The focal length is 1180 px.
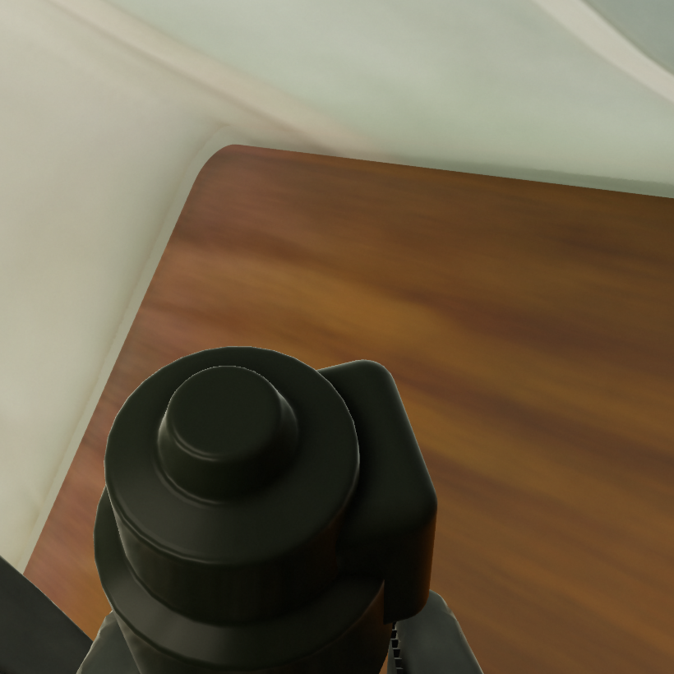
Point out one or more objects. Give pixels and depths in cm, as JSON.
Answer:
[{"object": "black mini tripod", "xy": [316, 560], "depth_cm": 6.5}]

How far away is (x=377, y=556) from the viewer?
0.068 m

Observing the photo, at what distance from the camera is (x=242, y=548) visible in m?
0.062

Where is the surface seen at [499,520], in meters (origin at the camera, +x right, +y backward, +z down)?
(0.052, -0.380, 0.059)

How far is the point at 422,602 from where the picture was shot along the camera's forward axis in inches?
3.01

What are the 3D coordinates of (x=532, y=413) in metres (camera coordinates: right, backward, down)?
(0.063, -0.385, 0.025)

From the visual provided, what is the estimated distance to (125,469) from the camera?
6.5 cm

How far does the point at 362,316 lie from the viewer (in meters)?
0.457

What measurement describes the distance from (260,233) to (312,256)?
42 millimetres

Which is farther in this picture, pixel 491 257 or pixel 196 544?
pixel 491 257

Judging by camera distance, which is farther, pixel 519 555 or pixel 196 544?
pixel 519 555

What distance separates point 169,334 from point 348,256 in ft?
0.373

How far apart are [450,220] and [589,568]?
14.7 cm

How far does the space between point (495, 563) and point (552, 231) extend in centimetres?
11.4

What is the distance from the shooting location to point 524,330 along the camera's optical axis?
39.8 centimetres

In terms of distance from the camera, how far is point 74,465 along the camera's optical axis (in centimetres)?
56.7

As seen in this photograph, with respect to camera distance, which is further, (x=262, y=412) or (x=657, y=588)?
(x=657, y=588)

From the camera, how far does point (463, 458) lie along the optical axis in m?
0.398
